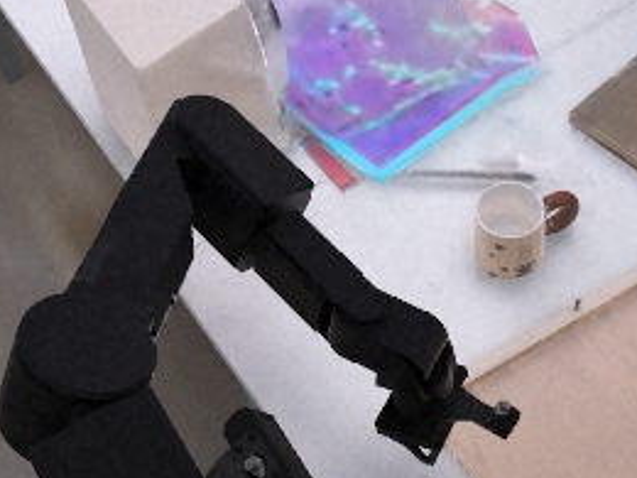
[INFO] more distant: the point at (608,359) or the point at (317,45): point at (317,45)
[INFO] nearer of the point at (162,447) and the point at (113,55): point at (162,447)
[INFO] less depth (the iridescent purple sheet near (373,84) vs the point at (618,390)): point at (618,390)
[INFO] the point at (214,189) depth from viewpoint (centimeters): 135
[INFO] distance from the iridescent purple sheet near (373,84) to the cream dotted mug near (518,219) (centimeters): 28
[INFO] the cream dotted mug near (518,219) vs the point at (197,133) nearer: point at (197,133)
